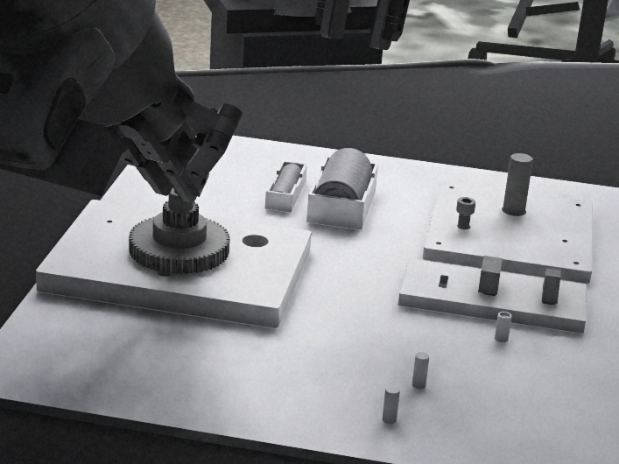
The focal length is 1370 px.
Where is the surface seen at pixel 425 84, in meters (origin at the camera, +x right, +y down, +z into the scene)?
(0.102, -0.130, 1.203)

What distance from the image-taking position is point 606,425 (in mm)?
739

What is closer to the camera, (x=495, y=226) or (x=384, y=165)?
(x=495, y=226)

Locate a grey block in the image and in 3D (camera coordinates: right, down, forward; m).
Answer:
[490, 280], at (0.111, 0.030, 0.836)

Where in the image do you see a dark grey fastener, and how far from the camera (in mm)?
(465,213), 912 mm

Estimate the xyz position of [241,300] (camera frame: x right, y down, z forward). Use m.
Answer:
(-0.040, 0.040, 0.806)

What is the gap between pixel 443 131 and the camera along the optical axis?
110.9 centimetres

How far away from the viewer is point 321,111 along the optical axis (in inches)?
44.51

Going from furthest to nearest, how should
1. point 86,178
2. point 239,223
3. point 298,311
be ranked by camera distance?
1. point 239,223
2. point 298,311
3. point 86,178

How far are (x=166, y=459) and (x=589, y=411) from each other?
233 millimetres

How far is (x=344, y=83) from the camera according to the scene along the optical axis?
119.2 cm

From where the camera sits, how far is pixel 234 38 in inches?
52.40

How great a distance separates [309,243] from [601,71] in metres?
0.49

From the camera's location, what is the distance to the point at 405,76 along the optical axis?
1.22 meters

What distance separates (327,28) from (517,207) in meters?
0.20

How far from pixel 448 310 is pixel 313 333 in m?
0.09

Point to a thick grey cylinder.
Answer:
[346,165]

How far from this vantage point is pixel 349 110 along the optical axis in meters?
1.14

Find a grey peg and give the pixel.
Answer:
(518,189)

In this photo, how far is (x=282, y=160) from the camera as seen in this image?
99.0 cm

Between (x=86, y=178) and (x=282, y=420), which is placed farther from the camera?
(x=282, y=420)
